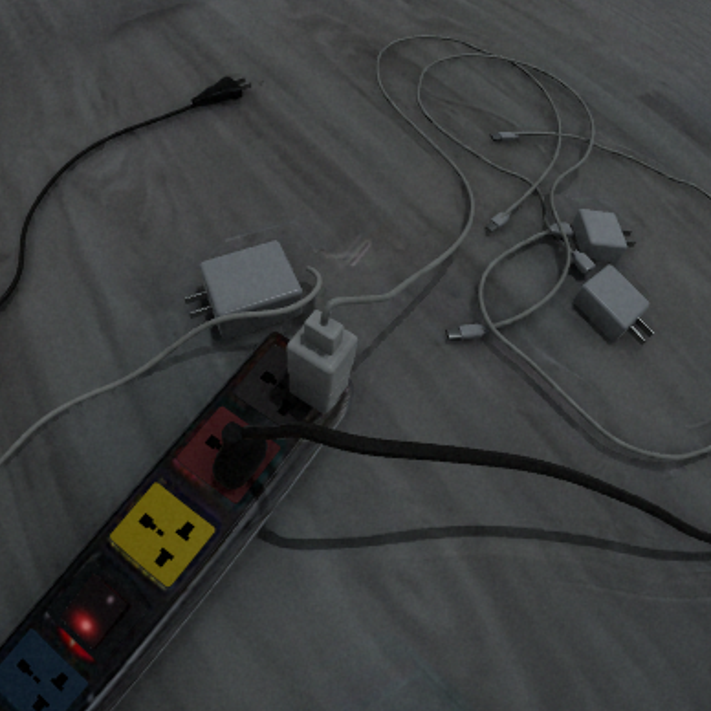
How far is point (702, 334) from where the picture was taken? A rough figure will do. 39 centimetres or so.
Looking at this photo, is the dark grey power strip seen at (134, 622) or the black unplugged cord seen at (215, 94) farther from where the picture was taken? I think the black unplugged cord.
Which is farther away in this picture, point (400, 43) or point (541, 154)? The more distant is point (400, 43).
